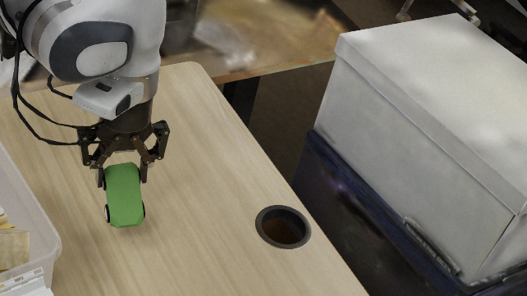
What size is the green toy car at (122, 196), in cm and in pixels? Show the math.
True size ≈ 9.7 cm
Edges: (118, 164), (126, 227)
Size in pixels = √((126 − 118)² + (227 − 164)²) = 64 px
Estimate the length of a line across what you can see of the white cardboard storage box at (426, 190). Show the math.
True size ≈ 48.0 cm
Edges: (321, 102), (515, 264)
Size in pixels = √((515 − 321)² + (264 − 102)²) = 253 px
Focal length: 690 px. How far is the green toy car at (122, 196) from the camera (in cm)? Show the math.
Distance = focal length × true size ÷ size in pixels = 690 × 9.7 ÷ 64 = 104.6 cm
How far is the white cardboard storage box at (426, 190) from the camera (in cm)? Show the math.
Distance = focal length × true size ÷ size in pixels = 690 × 48.0 ÷ 253 = 130.9 cm
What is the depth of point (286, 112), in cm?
269.9
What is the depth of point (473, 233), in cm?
120.5
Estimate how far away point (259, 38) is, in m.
1.688
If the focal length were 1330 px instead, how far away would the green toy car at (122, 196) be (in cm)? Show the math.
Distance = focal length × true size ÷ size in pixels = 1330 × 9.7 ÷ 64 = 201.6 cm
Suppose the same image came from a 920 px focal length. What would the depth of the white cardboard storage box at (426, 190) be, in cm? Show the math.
Distance = focal length × true size ÷ size in pixels = 920 × 48.0 ÷ 253 = 174.5 cm
